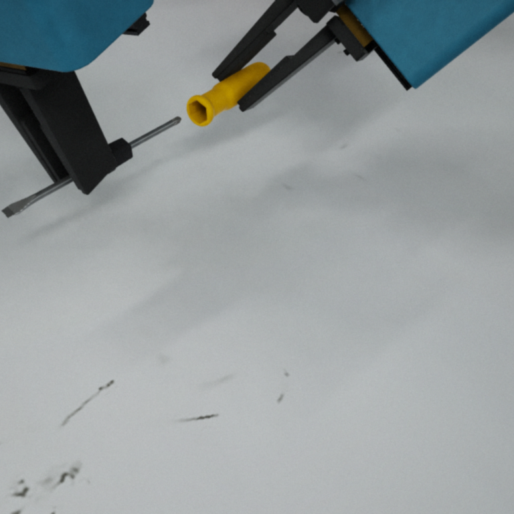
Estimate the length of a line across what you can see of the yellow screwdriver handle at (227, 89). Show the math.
Real size ≈ 1.7 cm
Opposite edges: (222, 80), (236, 105)
Size in the image = √((236 − 222)² + (105 − 80)²) = 29 px
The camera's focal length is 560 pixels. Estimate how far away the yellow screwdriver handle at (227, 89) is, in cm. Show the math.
Depth = focal length × real size / size in the image = 560 × 1.7 / 29 = 32.8 cm
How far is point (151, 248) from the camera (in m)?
0.359
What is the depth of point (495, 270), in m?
0.390
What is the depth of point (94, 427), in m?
0.271
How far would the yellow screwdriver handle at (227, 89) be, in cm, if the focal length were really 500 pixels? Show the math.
Depth = focal length × real size / size in the image = 500 × 1.7 / 29 = 29.3 cm
